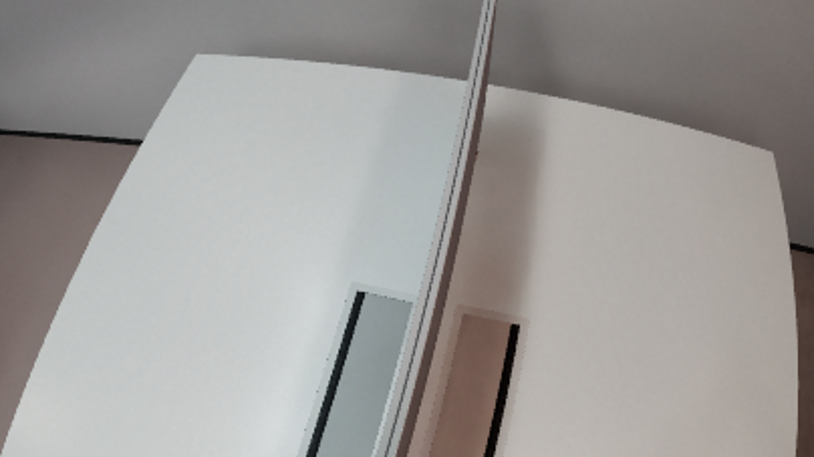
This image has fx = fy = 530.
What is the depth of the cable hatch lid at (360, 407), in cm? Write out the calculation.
Actual span ≈ 7.8 cm
Edges: (334, 400), (382, 414)
Span in pixels = √((382 − 334)² + (414 − 400)²) = 50 px
Depth = focal length × actual span ÷ span in pixels = 530 × 7.8 ÷ 50 = 82.7 cm
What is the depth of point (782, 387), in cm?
68.0
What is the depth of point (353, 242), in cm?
92.2
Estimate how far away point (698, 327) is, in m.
0.761
